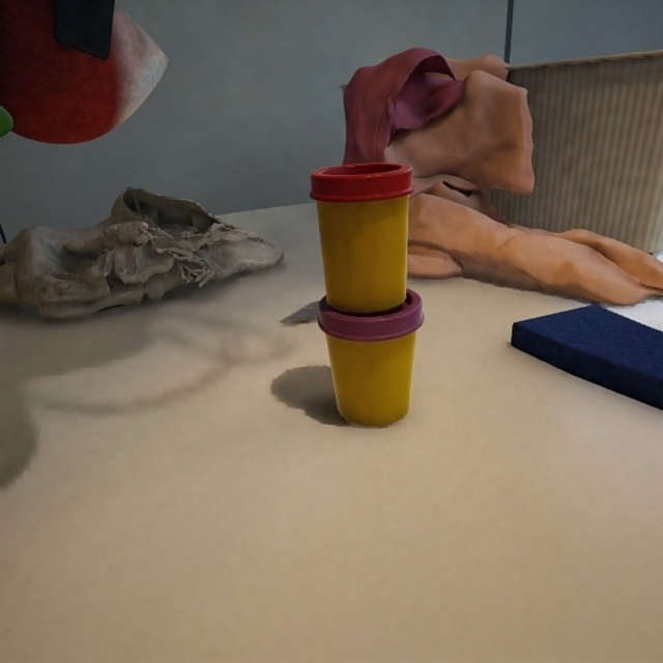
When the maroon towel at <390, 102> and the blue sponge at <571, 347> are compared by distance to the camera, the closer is the blue sponge.
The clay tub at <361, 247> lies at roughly 20.2 cm from the camera.
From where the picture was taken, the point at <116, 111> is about 23.8 cm away.
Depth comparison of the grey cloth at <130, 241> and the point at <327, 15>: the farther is the point at <327, 15>.
